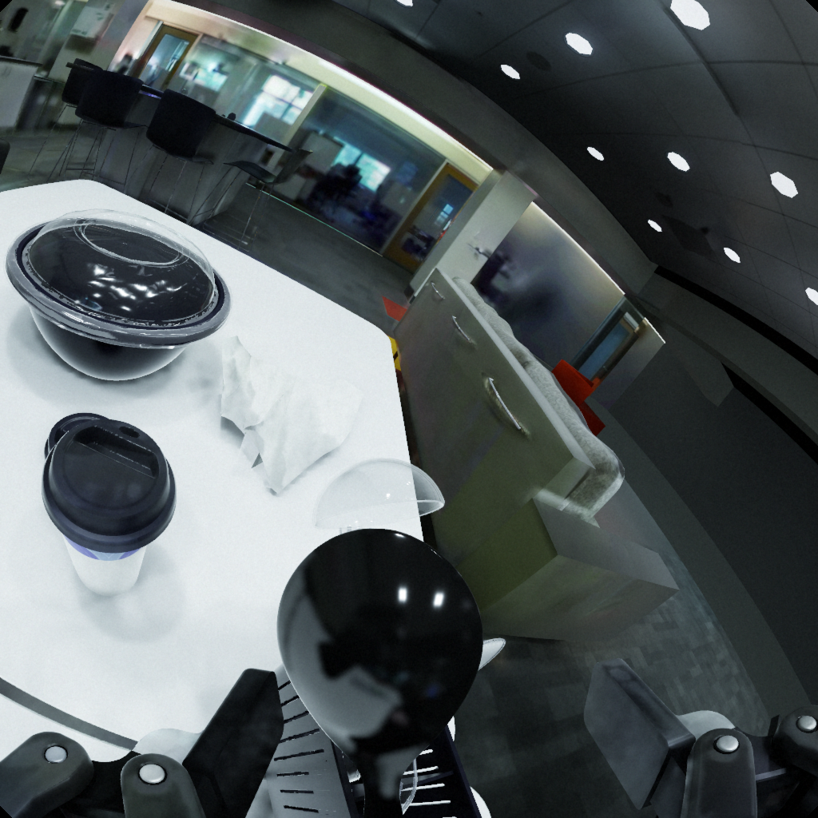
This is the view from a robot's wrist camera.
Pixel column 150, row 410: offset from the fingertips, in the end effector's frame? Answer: left by 26.0 cm, up by 8.5 cm, forward by 23.7 cm
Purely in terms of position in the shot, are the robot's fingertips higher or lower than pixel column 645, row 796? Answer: higher
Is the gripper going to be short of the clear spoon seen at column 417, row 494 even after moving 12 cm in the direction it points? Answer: no
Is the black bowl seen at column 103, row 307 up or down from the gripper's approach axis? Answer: up
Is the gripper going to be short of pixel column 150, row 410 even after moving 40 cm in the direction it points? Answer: no
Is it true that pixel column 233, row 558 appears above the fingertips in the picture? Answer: yes
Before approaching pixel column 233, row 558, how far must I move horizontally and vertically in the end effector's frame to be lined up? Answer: left by 14.5 cm, down by 3.5 cm
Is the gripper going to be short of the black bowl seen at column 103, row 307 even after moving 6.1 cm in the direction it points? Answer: yes
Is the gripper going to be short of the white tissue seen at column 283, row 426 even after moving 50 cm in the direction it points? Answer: no
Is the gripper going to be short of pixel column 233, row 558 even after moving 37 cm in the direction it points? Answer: no
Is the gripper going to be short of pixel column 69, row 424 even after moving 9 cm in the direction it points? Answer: yes
